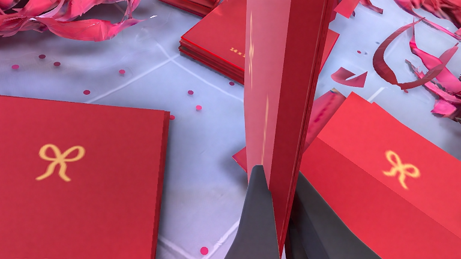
the flat red packaging seen at x=215, y=57 distance from viewpoint: 31.8 centimetres
side shift to align with the dark red ribbon seen at x=434, y=72: right by 24.4 centimetres
tool tip to the dark red ribbon seen at x=434, y=72 along axis: 28.9 centimetres
